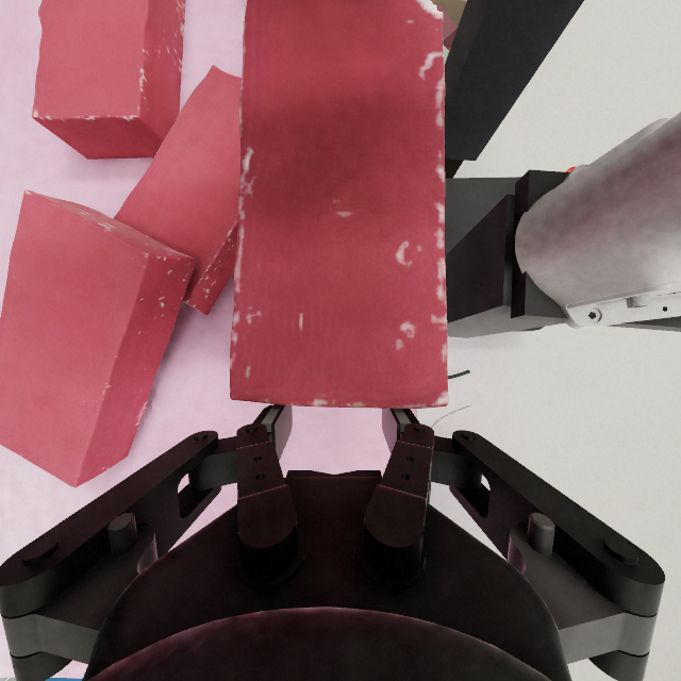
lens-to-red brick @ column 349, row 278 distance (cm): 12.9
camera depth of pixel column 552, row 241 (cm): 24.3
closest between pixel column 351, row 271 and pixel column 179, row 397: pixel column 351, row 271
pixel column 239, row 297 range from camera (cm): 12.9
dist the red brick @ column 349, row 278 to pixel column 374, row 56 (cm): 13.0
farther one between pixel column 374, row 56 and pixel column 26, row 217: pixel column 26, row 217
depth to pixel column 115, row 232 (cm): 19.6
